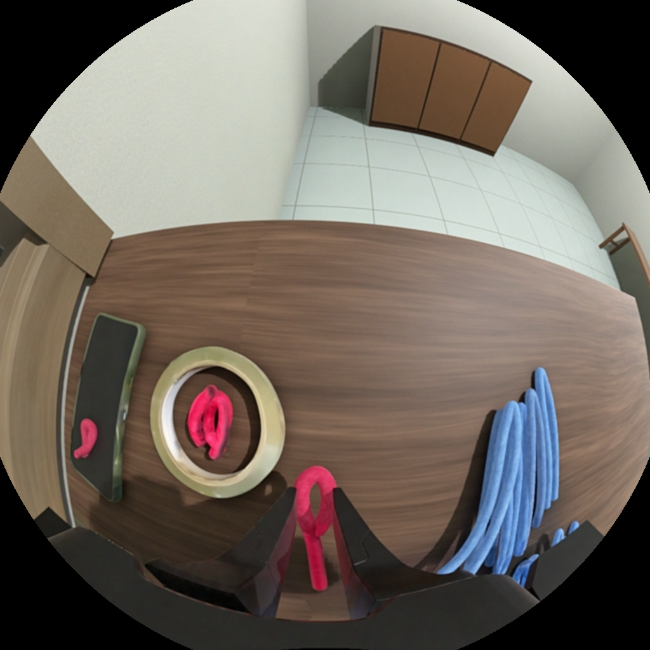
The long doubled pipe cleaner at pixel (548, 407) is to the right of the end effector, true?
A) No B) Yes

B) Yes

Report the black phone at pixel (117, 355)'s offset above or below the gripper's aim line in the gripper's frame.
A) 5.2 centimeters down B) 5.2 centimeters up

B) 5.2 centimeters up

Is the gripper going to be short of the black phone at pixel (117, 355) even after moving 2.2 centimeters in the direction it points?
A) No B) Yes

B) Yes

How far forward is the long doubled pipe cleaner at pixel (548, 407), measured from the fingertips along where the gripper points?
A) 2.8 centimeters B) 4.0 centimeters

B) 4.0 centimeters

